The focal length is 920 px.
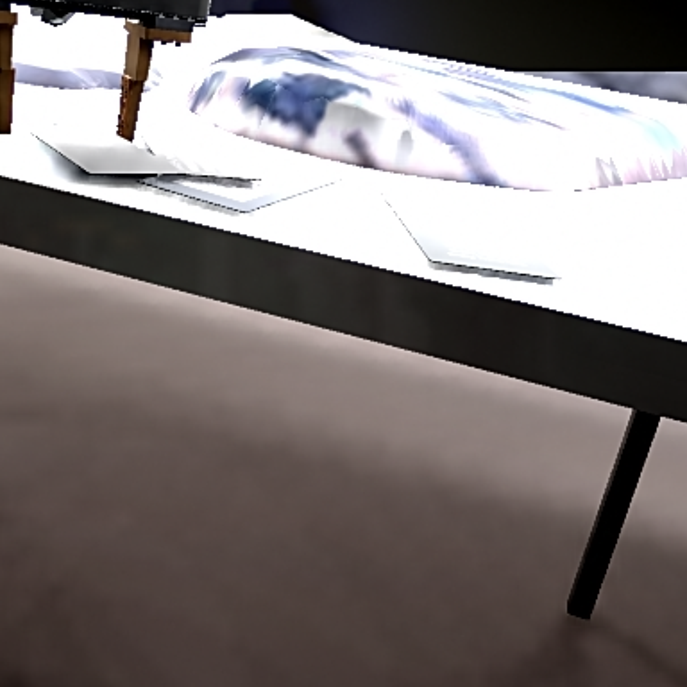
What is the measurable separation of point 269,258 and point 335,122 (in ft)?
0.69

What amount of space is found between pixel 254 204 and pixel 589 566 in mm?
1472

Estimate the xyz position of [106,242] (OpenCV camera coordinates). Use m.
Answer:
(-0.104, -0.044, 0.395)

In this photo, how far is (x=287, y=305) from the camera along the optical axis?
1.271ft

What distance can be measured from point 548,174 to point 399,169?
0.336ft

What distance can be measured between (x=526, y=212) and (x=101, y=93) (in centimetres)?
32.0

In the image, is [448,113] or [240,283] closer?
[240,283]

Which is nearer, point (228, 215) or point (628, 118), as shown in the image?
point (228, 215)

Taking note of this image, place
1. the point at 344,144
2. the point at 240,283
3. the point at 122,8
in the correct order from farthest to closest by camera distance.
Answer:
the point at 344,144 > the point at 122,8 > the point at 240,283

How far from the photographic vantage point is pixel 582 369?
0.37 meters

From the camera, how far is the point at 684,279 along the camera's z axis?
448 mm

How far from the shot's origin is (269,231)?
391 millimetres

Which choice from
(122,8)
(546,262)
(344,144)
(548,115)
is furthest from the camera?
(548,115)

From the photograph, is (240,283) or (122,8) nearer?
(240,283)

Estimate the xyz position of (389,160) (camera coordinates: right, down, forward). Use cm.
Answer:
(2.8, -11.2, 56.2)

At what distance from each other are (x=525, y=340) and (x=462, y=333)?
2.4cm

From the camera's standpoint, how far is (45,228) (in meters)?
0.40

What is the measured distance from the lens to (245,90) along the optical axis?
0.59 meters

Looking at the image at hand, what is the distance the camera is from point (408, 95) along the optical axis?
22.93 inches

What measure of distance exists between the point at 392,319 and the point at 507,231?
0.362 feet

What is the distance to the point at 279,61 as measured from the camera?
0.60m

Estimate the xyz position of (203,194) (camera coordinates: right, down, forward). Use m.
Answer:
(-0.065, -0.069, 0.418)

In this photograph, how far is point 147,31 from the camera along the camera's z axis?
0.48 m
